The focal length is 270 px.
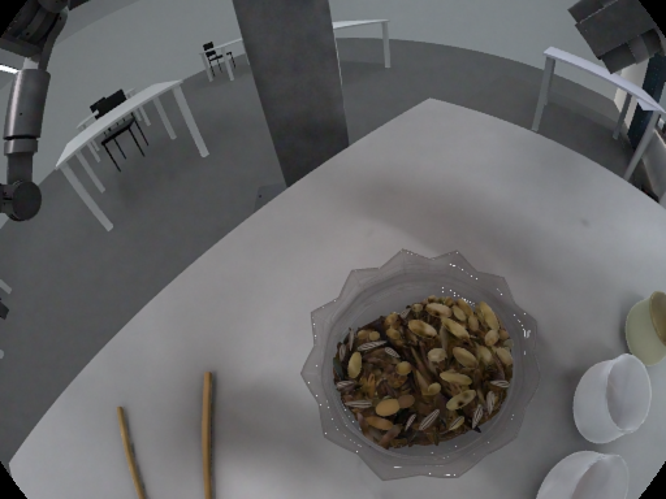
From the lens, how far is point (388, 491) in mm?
147

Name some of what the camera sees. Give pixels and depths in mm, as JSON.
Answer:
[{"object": "clear bowl", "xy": [402, 270], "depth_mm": 233}, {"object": "wooden chopstick", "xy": [207, 419], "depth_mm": 193}]

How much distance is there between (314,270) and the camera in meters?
0.292

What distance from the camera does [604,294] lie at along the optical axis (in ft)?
0.672

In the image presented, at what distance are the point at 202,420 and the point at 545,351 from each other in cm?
33.1

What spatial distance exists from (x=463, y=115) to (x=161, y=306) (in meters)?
0.650

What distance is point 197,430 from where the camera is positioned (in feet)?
0.629

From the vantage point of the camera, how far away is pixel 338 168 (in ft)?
1.339

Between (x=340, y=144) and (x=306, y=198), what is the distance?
0.199 meters

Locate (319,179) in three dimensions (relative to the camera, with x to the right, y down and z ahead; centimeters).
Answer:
(-2.0, -10.4, 39.5)

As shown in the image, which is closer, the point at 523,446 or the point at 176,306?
the point at 523,446

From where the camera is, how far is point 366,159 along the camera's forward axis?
415 mm

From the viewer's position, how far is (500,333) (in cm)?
18.8

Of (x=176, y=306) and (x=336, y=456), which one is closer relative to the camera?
(x=336, y=456)

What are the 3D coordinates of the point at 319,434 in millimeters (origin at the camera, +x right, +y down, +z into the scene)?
(-11, 151, 186)

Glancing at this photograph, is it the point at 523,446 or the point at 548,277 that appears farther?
the point at 548,277

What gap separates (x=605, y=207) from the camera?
0.926 feet

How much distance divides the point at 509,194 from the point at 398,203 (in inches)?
6.61
